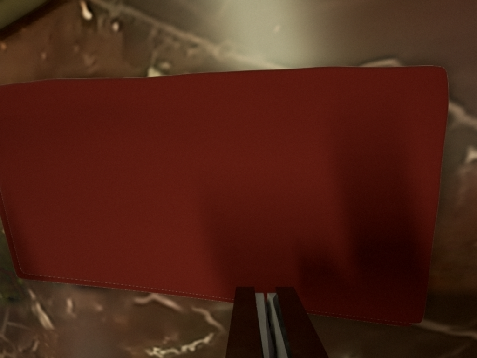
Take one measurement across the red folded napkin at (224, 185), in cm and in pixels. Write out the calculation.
True size ≈ 12.5 cm
Opposite edges: (224, 71), (224, 301)
Size in pixels = 301 - 71 = 230 px
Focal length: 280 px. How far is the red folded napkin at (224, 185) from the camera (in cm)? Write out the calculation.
Distance from the camera = focal length · true size / size in pixels = 280 · 12.5 / 230 = 15.2 cm
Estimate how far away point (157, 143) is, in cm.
14.8
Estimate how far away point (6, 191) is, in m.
0.179
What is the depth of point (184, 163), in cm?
14.8
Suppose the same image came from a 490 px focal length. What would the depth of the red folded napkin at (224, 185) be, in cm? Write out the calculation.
Distance from the camera = focal length · true size / size in pixels = 490 · 12.5 / 230 = 26.6 cm
